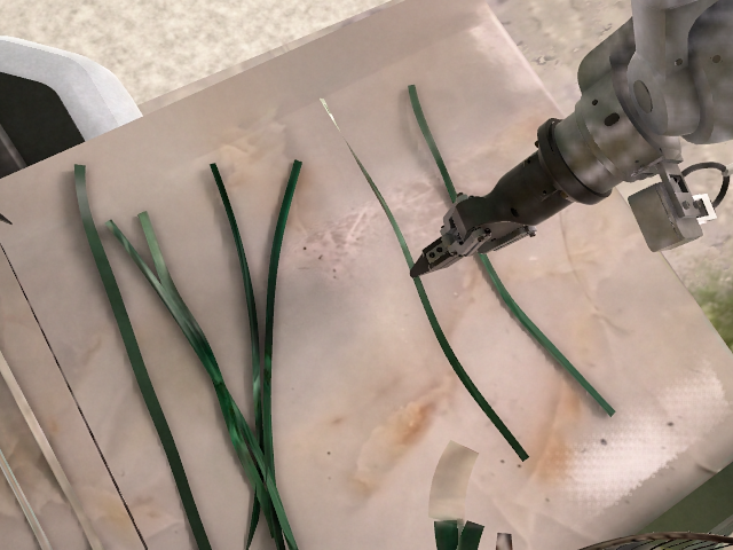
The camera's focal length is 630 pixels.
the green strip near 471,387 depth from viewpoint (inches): 23
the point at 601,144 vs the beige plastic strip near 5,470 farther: beige plastic strip near 5,470
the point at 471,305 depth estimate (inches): 25
